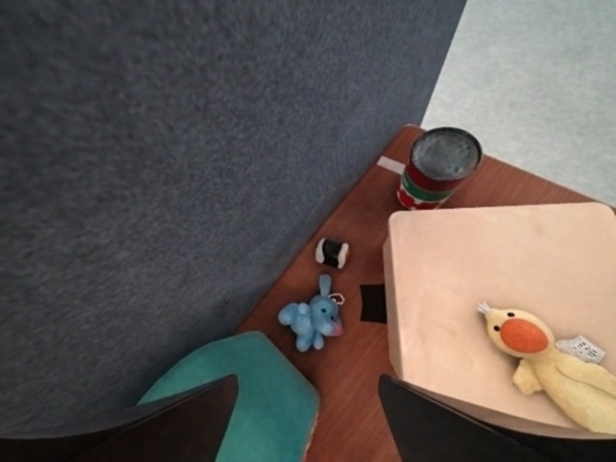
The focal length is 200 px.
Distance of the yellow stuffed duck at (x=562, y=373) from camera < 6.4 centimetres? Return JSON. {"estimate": false}
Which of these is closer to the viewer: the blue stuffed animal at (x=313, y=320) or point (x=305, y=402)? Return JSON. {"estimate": "point (x=305, y=402)"}
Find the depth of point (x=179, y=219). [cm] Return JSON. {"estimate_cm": 11.6}
